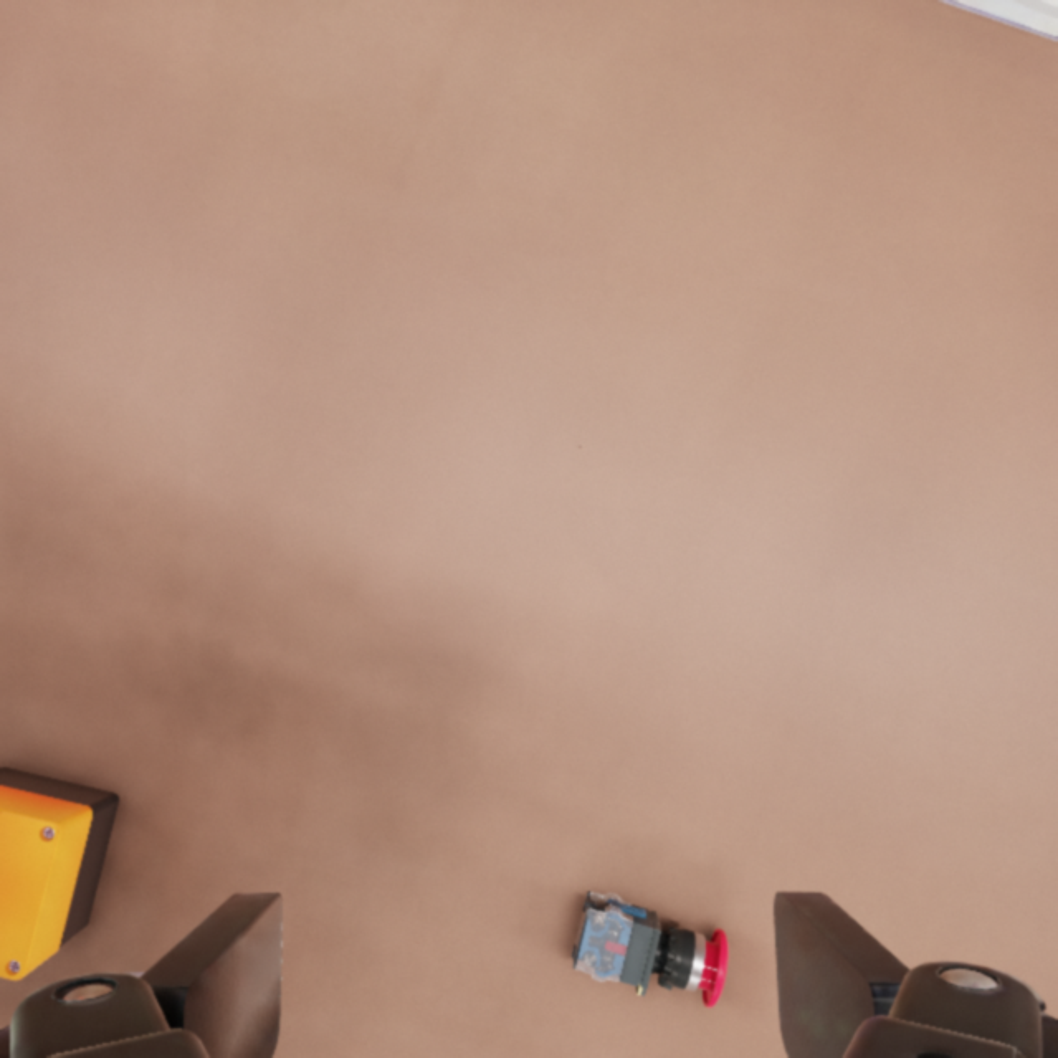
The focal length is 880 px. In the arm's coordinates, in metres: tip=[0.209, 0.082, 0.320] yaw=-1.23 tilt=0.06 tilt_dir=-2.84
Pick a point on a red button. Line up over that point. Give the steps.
Red button: at (627, 954)
Spot straight below the gripper: (532, 681)
Gap right in the image ≈ 0.050 m
Gap up in the image ≈ -0.139 m
Image right, in the arm's axes = (cos(yaw), sin(yaw)) = (cos(-1.23), sin(-1.23)) = (0.334, -0.942)
Image up, in the arm's axes = (-sin(yaw), cos(yaw)) = (0.942, 0.334)
Move = gap right × image right + gap up × image up = 0.050 × (0.334, -0.942) + (-0.139) × (0.942, 0.334) = (-0.114, -0.094) m
Goal = tip + move = (0.209, 0.082) + (-0.114, -0.094) = (0.095, -0.012) m
Distance to move = √((-0.114)² + (-0.094)²) = 0.148 m
Lined up before the move (within 0.02 m)? 0.148 ≥ 0.02, so no
